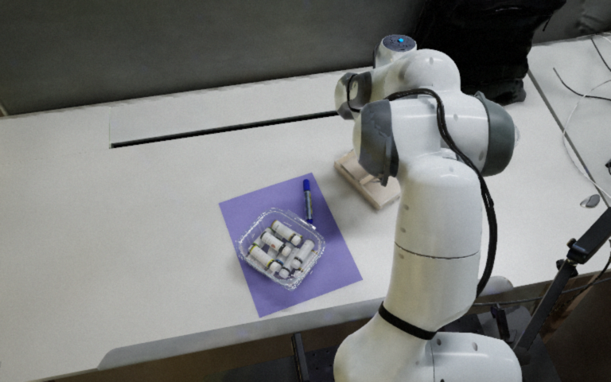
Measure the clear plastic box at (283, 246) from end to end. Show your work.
Actual span ≈ 18.5 cm
Endpoints: (250, 223), (312, 267)
Span in the image = √((312 - 250)² + (267 - 223)²) = 76 px
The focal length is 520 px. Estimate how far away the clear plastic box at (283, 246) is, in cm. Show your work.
Distance from the camera = focal length · actual span / span in the image = 520 · 18.5 / 76 = 126.6 cm
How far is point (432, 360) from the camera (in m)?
0.684
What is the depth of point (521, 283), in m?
1.230
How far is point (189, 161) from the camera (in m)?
1.414
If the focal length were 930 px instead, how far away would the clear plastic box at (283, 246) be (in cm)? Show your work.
Distance from the camera = focal length · actual span / span in the image = 930 · 18.5 / 76 = 226.4 cm
